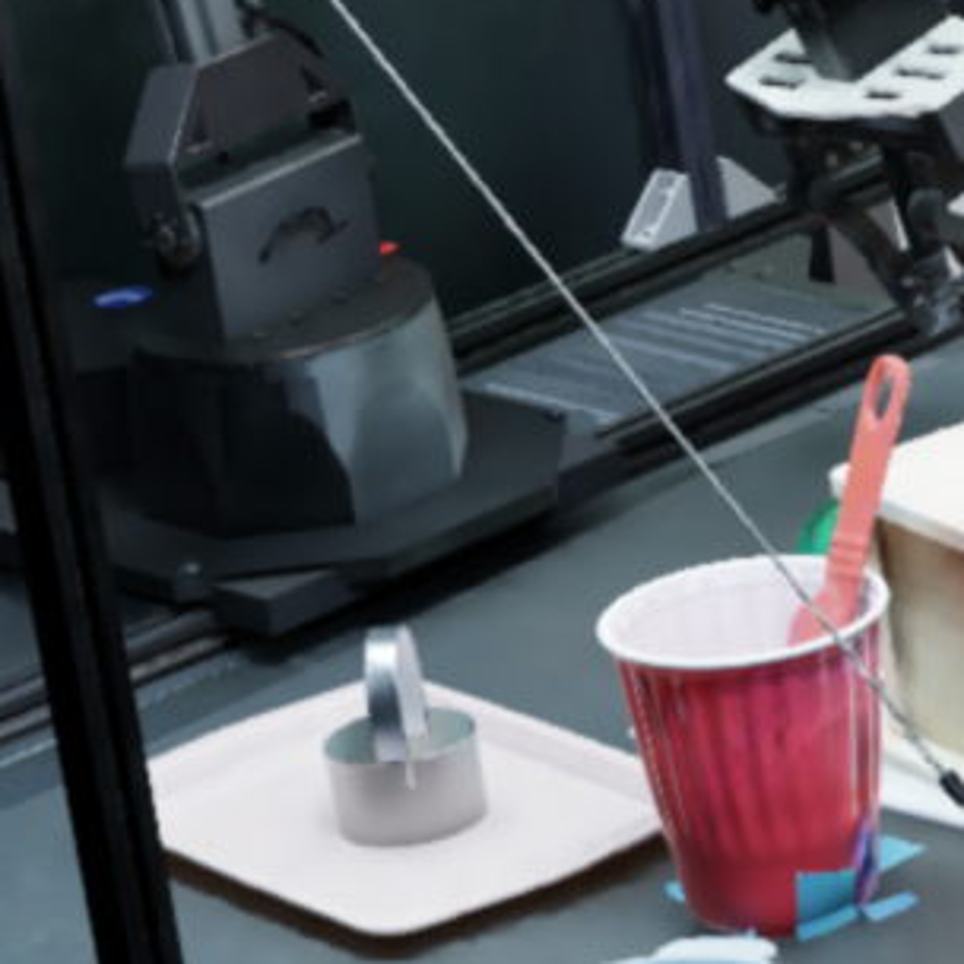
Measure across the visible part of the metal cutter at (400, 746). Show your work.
Actual span ≈ 7.9 cm
Edge pixels: (380, 628), (418, 846)
Apparent span = √((418 - 380)² + (846 - 628)²) = 221 px
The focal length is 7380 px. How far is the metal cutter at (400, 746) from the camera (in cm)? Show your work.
Distance = focal length · actual span / apparent span = 7380 · 7.9 / 221 = 263.8 cm
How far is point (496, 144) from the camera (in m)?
3.212
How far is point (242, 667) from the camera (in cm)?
285.0
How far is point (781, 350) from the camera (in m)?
3.057
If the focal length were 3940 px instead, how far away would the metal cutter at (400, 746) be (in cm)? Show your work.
Distance = focal length · actual span / apparent span = 3940 · 7.9 / 221 = 140.8 cm
